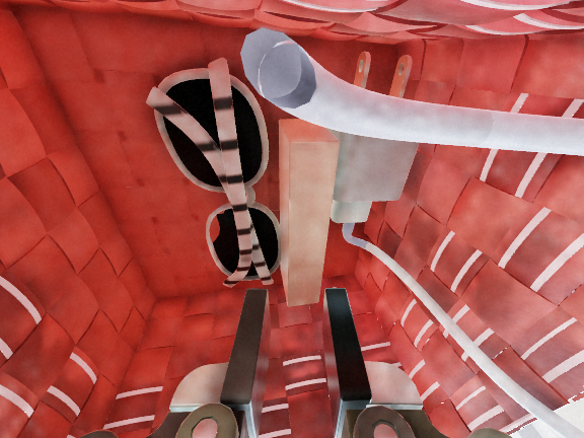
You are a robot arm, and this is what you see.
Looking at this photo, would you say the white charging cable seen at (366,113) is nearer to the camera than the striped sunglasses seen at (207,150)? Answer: yes
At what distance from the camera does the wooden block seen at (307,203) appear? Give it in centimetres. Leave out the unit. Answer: 8.5
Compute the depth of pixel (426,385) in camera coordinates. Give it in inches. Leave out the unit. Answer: 3.6
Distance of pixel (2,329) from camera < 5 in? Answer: yes
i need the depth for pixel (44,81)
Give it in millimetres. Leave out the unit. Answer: 76
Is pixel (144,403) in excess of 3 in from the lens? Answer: yes
